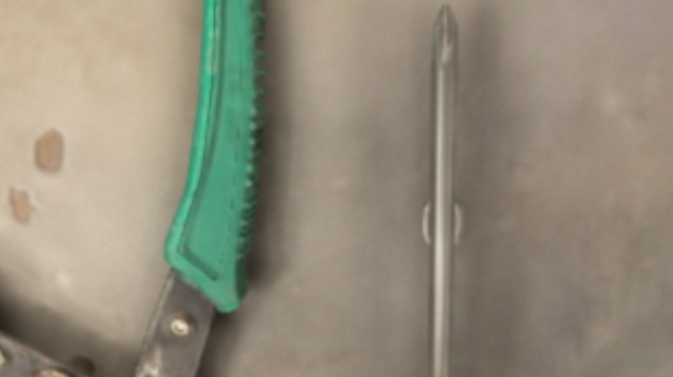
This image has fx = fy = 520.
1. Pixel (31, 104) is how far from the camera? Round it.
about 0.13 metres
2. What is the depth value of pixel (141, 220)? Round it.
about 0.13 metres
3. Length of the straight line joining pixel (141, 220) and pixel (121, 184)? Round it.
about 0.01 metres
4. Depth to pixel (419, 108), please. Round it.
about 0.12 metres
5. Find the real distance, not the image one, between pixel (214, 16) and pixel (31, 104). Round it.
about 0.05 metres
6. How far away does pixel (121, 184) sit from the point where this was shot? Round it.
about 0.13 metres
